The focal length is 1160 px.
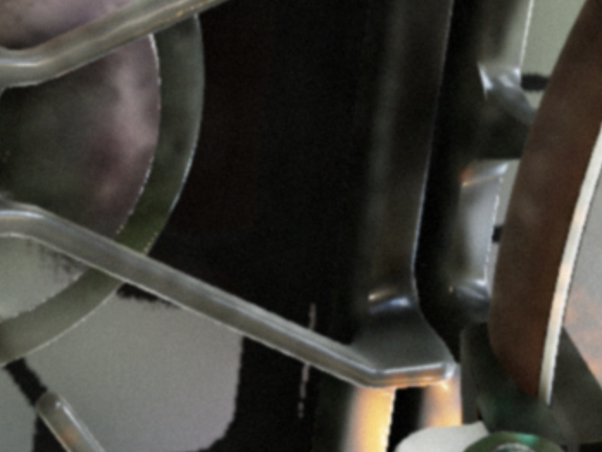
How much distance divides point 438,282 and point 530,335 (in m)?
0.144

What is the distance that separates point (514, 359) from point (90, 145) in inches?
4.55

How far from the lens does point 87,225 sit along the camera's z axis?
0.236 metres

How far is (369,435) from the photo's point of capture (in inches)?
11.26

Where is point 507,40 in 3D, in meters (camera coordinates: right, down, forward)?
(0.048, -0.043, 0.274)

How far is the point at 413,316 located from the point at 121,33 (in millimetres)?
108

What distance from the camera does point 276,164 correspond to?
285 millimetres

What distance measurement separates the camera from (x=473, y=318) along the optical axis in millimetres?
278

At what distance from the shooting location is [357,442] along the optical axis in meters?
0.285

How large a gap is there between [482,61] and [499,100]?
0.036 ft

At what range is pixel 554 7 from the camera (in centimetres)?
31.5

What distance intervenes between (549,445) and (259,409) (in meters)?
0.187

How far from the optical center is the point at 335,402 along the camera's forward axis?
0.283 metres

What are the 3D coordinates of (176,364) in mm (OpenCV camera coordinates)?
(-31, 34, 286)

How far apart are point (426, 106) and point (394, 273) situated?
0.131ft

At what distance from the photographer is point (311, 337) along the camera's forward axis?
23.9 centimetres

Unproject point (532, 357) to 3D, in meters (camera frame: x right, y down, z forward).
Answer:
(0.028, 0.016, 0.140)

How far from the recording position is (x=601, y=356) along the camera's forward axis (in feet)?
0.649
